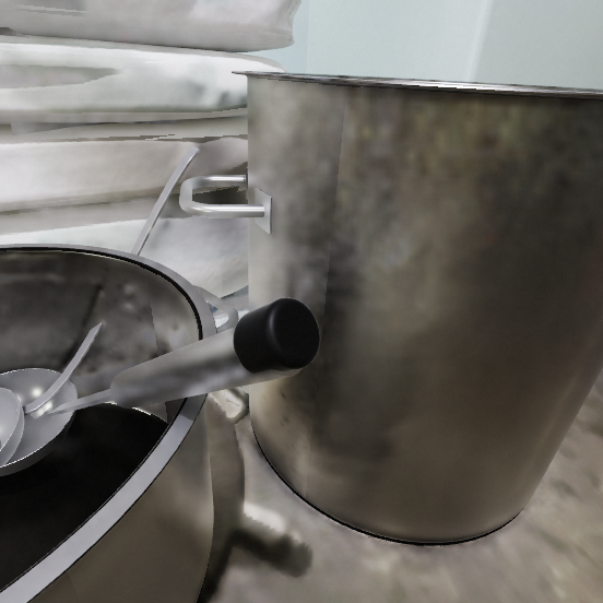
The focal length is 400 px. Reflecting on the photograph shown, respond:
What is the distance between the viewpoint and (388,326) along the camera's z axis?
0.29m

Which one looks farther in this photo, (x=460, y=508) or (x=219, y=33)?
(x=219, y=33)

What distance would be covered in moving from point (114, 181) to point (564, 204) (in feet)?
1.57

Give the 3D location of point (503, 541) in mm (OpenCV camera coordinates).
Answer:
(204, 243, 417)

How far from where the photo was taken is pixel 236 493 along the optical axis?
17.35 inches

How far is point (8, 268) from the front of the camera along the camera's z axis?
42.3 cm

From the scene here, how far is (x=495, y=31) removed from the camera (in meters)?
0.65

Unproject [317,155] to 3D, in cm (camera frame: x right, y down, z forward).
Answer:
(1.0, -9.7, 26.0)

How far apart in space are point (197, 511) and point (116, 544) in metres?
0.11

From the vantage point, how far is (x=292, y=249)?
31.0cm

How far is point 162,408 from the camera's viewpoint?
1.647ft

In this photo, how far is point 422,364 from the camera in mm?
292

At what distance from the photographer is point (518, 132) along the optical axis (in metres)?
0.21

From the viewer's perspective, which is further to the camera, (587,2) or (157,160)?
(587,2)

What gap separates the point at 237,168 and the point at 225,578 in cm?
49.7

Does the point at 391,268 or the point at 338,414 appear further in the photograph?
the point at 338,414

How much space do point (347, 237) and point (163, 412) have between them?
1.195 ft

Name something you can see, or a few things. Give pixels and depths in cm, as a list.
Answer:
- steel pot (437, 223): 24.1 cm
- long steel ladle (12, 424): 46.2 cm
